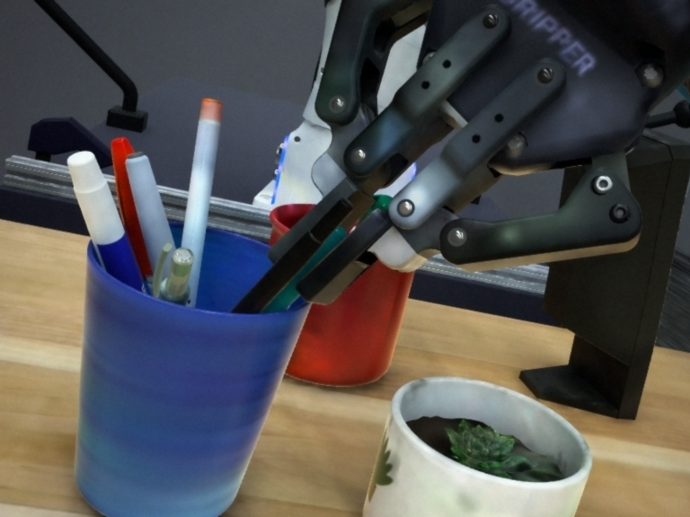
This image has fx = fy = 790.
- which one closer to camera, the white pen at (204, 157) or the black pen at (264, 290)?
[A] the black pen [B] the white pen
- [A] the black pen
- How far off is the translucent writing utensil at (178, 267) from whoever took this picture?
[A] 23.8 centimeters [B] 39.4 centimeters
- [A] 23.8 centimeters
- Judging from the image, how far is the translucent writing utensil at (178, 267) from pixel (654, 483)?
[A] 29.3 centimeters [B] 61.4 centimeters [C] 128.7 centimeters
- [A] 29.3 centimeters
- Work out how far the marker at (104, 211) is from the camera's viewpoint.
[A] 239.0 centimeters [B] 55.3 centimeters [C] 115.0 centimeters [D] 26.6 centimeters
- [D] 26.6 centimeters
